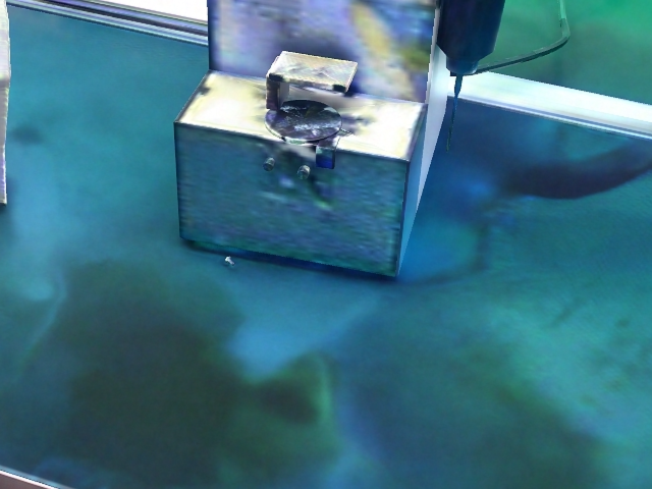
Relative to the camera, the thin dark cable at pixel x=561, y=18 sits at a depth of 84.6 centimeters.
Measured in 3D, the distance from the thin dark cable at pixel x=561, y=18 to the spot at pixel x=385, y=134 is 32.9 centimeters.
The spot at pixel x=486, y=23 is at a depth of 57.2 centimeters.
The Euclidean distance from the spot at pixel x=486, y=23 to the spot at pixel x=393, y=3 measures 5.1 centimeters.
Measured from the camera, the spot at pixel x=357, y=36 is 59.3 centimeters away.
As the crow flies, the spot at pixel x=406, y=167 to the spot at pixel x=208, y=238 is 13.2 centimeters.
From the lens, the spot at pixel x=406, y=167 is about 56.4 centimeters away.
